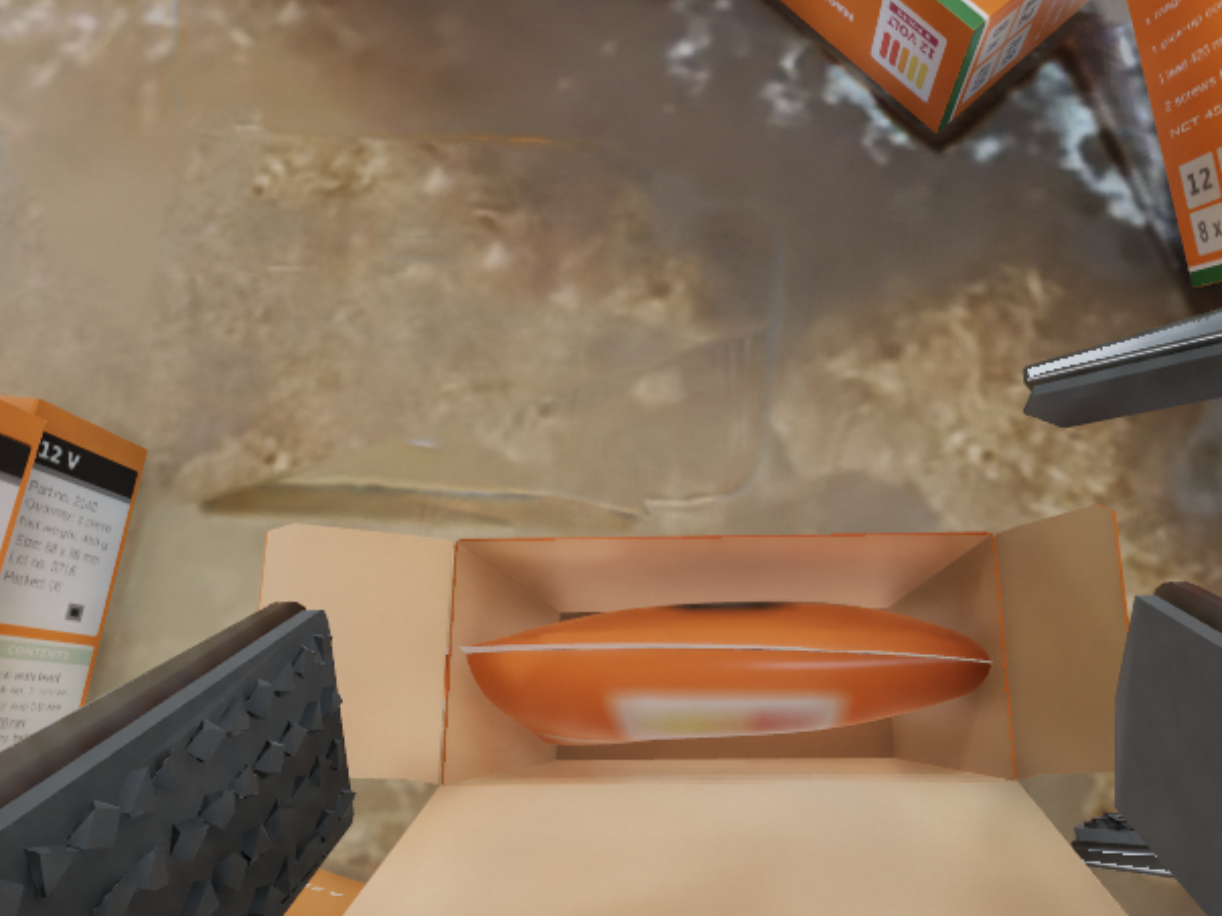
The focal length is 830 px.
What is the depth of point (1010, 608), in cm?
15.4
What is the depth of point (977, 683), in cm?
16.7
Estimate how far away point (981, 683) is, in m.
0.167
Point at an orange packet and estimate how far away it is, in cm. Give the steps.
Position in the image: (771, 657)
Edge pixels: (478, 683), (986, 653)
Size in the image = sqrt((986 - 478)^2 + (683 - 653)^2) = 509 px
True size: about 10.3 cm
Distance from the camera = focal length * true size / size in the image = 830 * 10.3 / 509 = 16.8 cm
